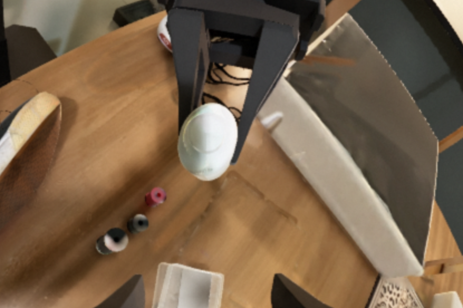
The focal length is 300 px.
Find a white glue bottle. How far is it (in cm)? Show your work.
Position in the image: (206, 126)
Edge pixels: (195, 176), (219, 104)
Apparent size = √((219 − 195)² + (176 − 104)²) = 76 px
Actual size ≈ 3.5 cm
Distance = focal length × actual size / apparent size = 300 × 3.5 / 76 = 13.8 cm
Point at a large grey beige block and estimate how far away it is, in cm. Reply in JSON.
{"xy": [345, 140], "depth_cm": 39.8}
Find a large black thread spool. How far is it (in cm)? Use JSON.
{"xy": [111, 238], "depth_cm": 24.2}
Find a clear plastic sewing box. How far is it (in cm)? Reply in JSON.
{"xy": [198, 295], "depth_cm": 29.1}
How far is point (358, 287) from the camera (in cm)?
42.8
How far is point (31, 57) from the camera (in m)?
0.864
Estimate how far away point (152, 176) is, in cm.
34.9
